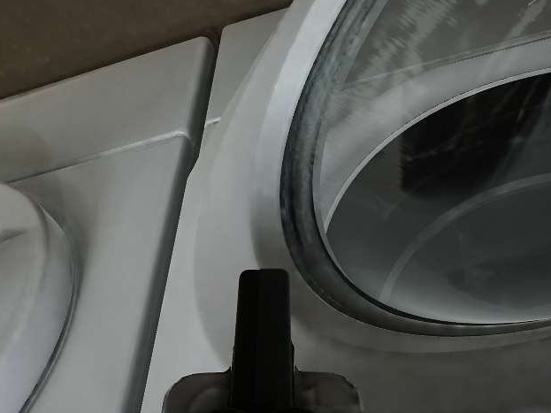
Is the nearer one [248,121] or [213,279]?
[213,279]

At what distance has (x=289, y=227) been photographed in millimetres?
356

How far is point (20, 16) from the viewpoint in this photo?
0.902 metres

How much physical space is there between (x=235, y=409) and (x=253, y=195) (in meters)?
0.283

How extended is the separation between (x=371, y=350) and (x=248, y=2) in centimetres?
77.3

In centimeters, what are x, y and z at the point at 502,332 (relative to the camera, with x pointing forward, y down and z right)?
(19.3, 4.2, 7.6)

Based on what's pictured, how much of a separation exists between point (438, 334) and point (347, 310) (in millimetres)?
59

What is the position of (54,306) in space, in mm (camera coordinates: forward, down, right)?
(475, 82, -181)

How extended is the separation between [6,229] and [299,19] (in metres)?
0.337

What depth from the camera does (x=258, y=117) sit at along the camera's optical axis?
43.7 cm

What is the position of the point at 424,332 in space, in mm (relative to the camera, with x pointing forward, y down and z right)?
(222, 48, 57)

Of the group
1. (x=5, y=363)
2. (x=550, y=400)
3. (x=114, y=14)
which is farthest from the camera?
(x=114, y=14)

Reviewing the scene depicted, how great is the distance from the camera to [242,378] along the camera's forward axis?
103 mm

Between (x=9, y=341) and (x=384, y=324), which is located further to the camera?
(x=9, y=341)

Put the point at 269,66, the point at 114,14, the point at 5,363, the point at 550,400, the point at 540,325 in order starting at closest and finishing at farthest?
the point at 550,400 → the point at 540,325 → the point at 5,363 → the point at 269,66 → the point at 114,14

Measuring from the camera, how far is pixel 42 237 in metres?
0.516

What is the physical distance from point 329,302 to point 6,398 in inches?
10.83

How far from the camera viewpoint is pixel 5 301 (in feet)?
1.527

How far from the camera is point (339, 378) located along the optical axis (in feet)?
0.348

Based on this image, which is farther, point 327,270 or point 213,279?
point 213,279

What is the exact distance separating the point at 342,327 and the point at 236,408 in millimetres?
144

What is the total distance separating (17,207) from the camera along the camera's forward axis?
0.574 m

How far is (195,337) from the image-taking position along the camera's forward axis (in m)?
0.320
